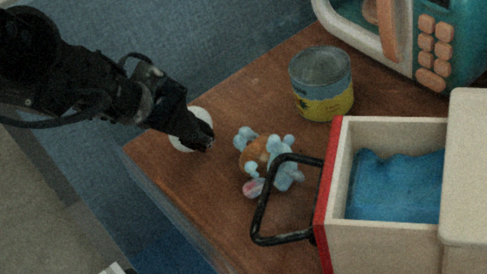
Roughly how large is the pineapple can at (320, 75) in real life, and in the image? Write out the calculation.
Physical size ≈ 8.3 cm
Opposite edges: (317, 45), (325, 122)
Apparent size = √((325 − 317)² + (122 − 45)²) = 77 px
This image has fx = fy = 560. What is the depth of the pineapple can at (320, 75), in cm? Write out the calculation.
Depth = focal length × physical size / apparent size = 560 × 8.3 / 77 = 60.4 cm
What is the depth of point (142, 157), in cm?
60.1
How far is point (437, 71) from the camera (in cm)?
56.2
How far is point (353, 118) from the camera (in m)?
0.476
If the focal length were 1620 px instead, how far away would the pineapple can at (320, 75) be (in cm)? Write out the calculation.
Depth = focal length × physical size / apparent size = 1620 × 8.3 / 77 = 174.6 cm
